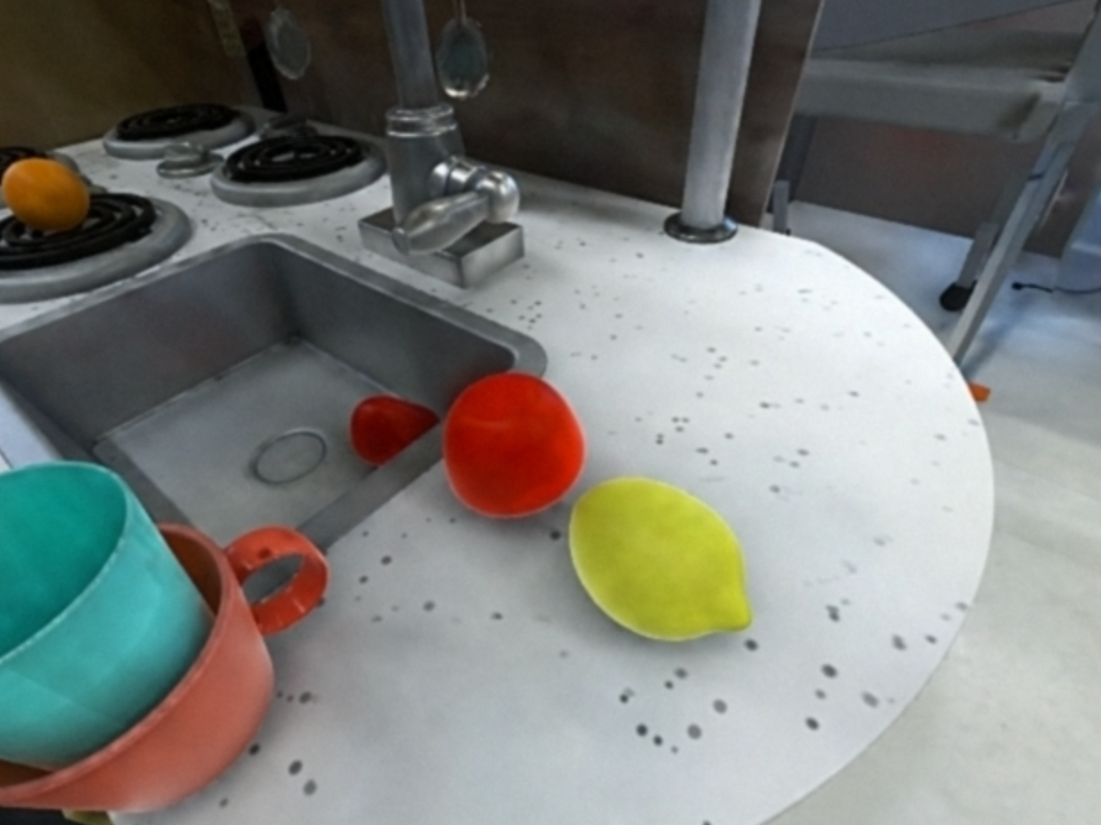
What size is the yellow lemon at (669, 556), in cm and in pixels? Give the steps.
Physical size ~ 4.1 cm
Endpoints: (576, 569), (739, 547)
Size in the image = sqrt((739 - 576)**2 + (569 - 547)**2) = 164 px
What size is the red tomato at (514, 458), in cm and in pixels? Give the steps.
Physical size ~ 4.5 cm
Endpoints: (514, 372), (514, 516)
Size in the image = 516 - 372 = 144 px
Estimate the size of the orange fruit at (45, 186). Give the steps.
Physical size ~ 4.0 cm
Endpoints: (45, 159), (45, 230)
Size in the image = 230 - 159 = 71 px
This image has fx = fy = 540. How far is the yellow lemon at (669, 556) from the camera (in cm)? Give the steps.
Distance from the camera = focal length * physical size / size in the image = 540 * 4.1 / 164 = 13.5 cm
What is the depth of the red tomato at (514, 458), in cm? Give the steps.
Distance from the camera = focal length * physical size / size in the image = 540 * 4.5 / 144 = 16.9 cm
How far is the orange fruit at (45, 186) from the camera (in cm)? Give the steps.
Distance from the camera = focal length * physical size / size in the image = 540 * 4.0 / 71 = 30.4 cm
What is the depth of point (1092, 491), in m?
0.879
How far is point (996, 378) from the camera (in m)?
1.090
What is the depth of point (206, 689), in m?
0.108
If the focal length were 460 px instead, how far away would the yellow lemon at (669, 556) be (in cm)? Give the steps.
Distance from the camera = focal length * physical size / size in the image = 460 * 4.1 / 164 = 11.5 cm
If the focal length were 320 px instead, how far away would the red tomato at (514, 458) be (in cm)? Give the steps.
Distance from the camera = focal length * physical size / size in the image = 320 * 4.5 / 144 = 10.0 cm
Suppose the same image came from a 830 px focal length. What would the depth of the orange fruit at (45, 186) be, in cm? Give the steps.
Distance from the camera = focal length * physical size / size in the image = 830 * 4.0 / 71 = 46.8 cm
